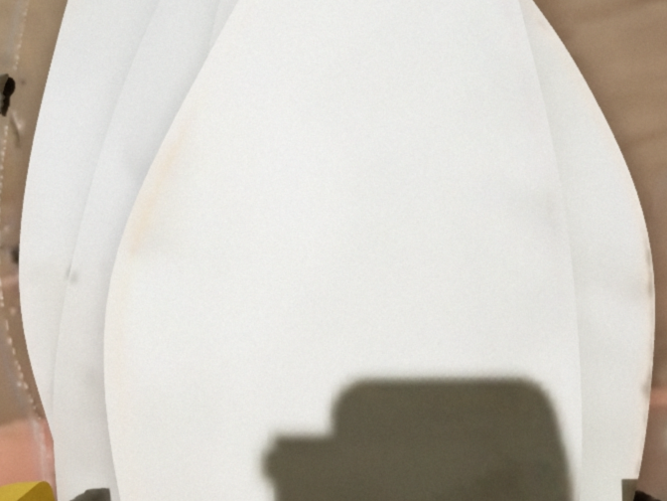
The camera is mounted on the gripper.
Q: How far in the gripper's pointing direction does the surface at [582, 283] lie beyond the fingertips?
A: 2.9 centimetres.
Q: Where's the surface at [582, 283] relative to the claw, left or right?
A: Right.
